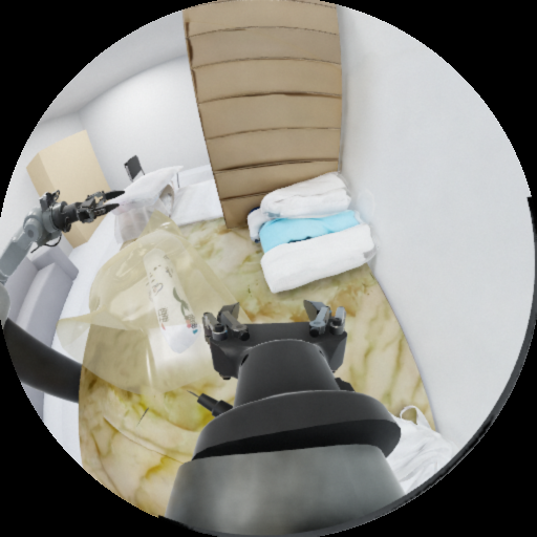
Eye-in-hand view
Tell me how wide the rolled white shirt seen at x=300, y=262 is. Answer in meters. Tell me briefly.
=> About 0.08 m, judging by the image.
